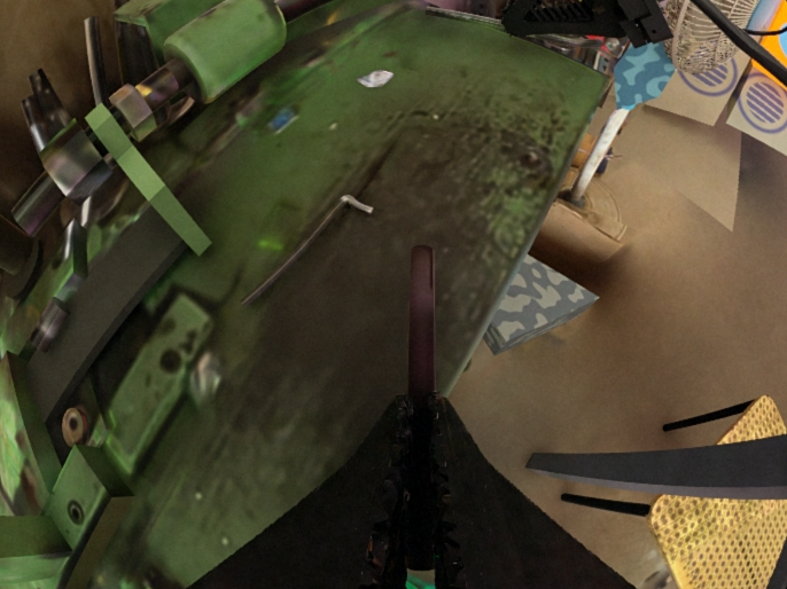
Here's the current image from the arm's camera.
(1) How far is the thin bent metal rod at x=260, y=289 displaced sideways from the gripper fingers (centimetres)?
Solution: left: 7.1 centimetres
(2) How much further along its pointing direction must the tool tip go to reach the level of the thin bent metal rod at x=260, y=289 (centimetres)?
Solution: 6.7 centimetres
